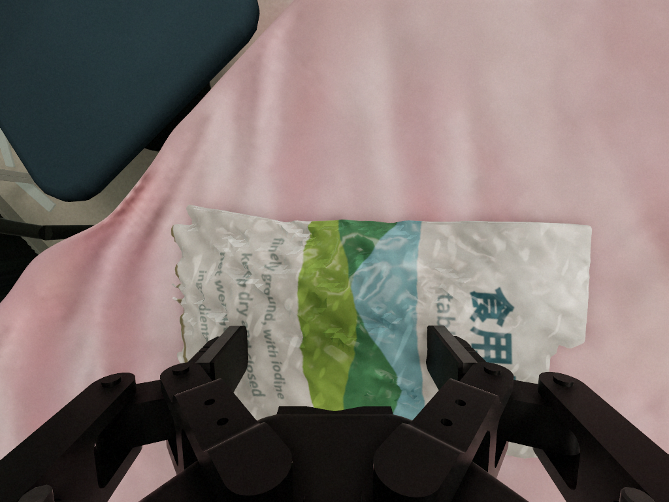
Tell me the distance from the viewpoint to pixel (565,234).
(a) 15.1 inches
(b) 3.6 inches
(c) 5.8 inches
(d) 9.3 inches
(c)
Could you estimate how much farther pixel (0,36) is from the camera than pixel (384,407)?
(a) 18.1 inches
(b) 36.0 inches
(a)
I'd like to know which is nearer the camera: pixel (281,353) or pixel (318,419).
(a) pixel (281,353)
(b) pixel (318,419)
(b)
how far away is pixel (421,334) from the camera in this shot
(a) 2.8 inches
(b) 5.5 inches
(b)
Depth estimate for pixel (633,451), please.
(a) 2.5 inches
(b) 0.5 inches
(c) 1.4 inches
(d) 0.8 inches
(a)
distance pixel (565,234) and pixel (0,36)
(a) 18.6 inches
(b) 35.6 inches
(b)
